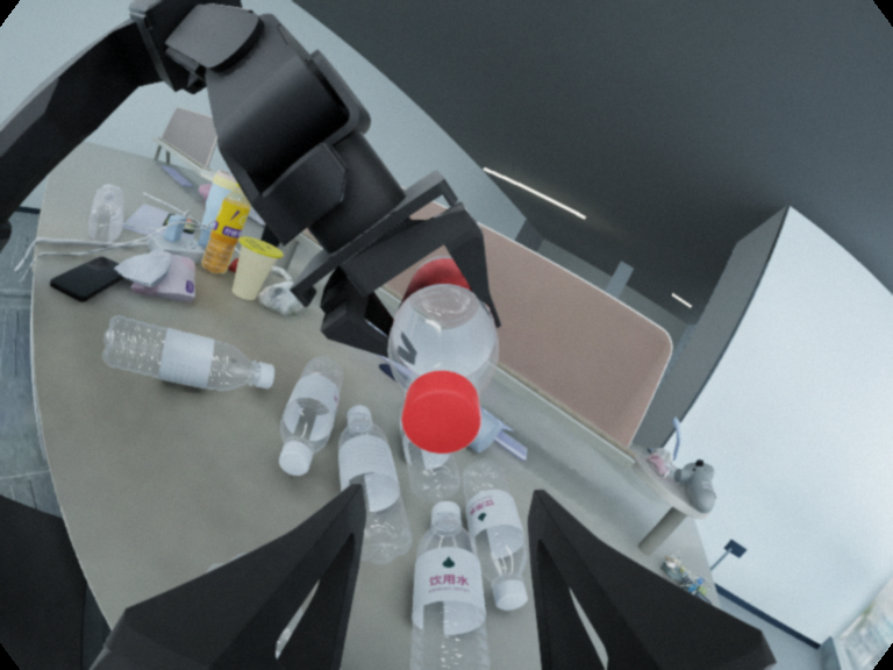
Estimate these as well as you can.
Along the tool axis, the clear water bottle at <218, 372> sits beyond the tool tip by 23.7 cm.
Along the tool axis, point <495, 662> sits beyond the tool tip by 4.6 cm.
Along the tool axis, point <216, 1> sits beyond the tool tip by 18.5 cm.
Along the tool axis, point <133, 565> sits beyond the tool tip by 1.0 cm.
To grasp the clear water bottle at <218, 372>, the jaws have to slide left.
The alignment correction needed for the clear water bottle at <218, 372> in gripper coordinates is 25.8 cm to the left and 7.9 cm down.
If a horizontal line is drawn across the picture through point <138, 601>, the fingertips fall above it.
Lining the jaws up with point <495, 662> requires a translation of 4.1 cm to the right and 26.4 cm down.
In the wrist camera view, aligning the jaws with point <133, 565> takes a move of 21.7 cm to the left and 12.3 cm down.
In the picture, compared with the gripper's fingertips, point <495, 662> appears lower.
